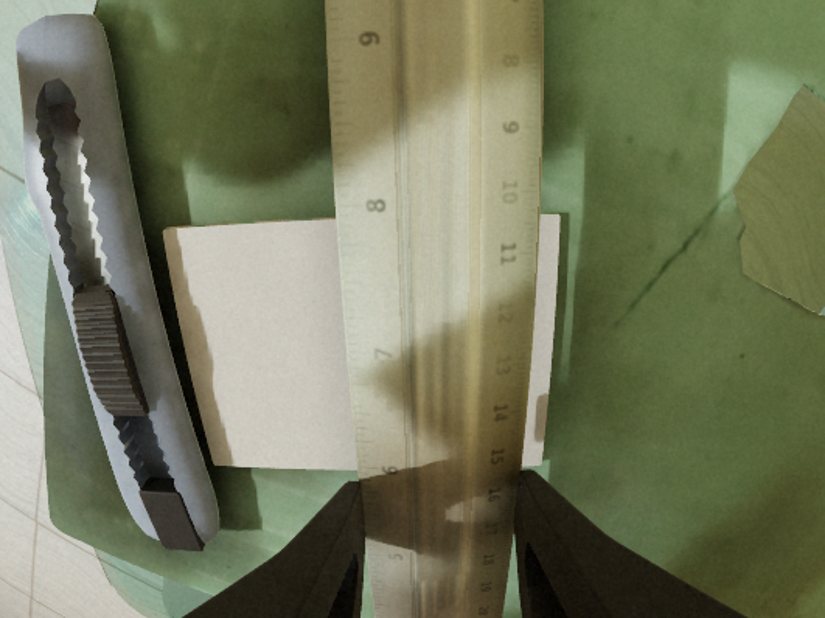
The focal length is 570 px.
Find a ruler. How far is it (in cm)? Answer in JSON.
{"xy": [440, 438], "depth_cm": 10.0}
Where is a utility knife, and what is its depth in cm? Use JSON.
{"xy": [131, 376], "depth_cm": 12.1}
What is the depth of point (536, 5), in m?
0.073
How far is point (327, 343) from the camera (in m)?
0.129
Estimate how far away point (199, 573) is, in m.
0.166
